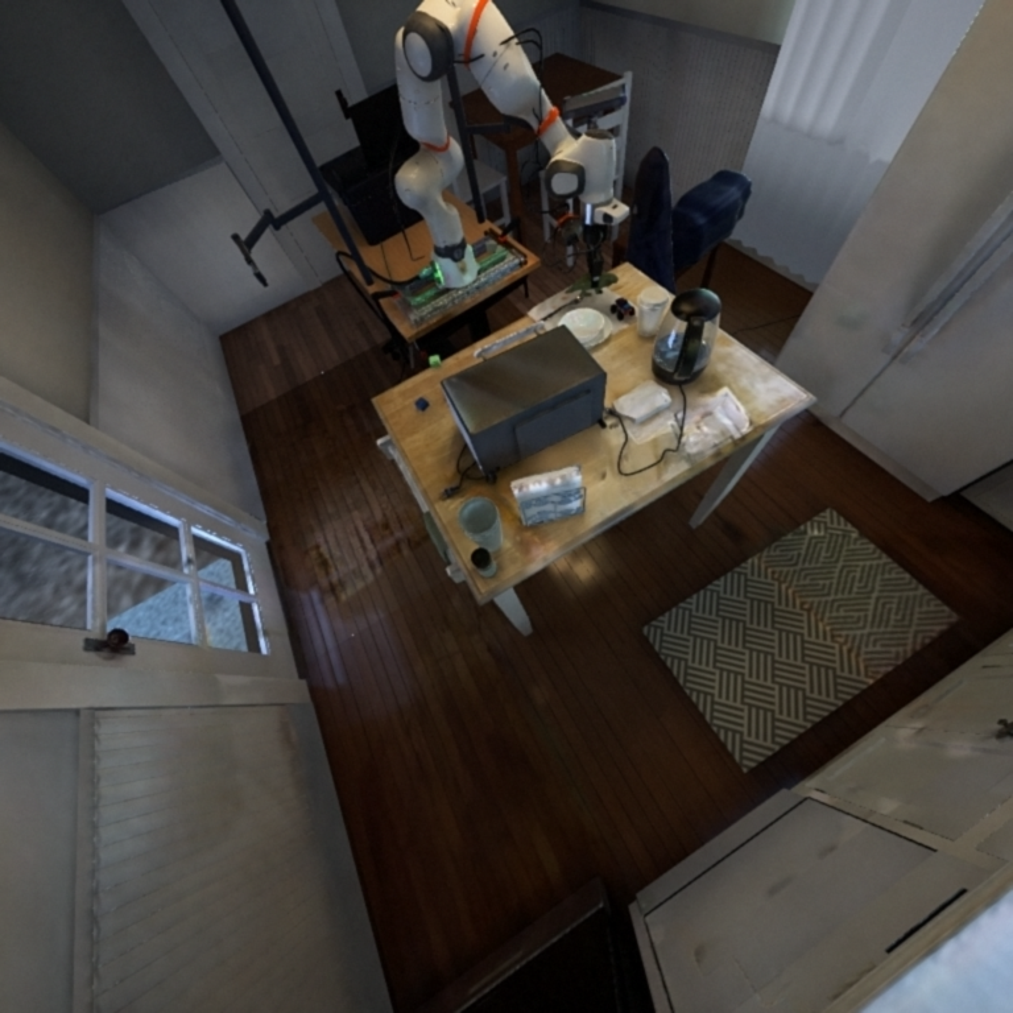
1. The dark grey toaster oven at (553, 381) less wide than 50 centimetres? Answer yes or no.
Yes.
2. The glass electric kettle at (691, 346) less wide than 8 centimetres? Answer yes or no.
No.
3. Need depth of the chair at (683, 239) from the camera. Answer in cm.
180.8
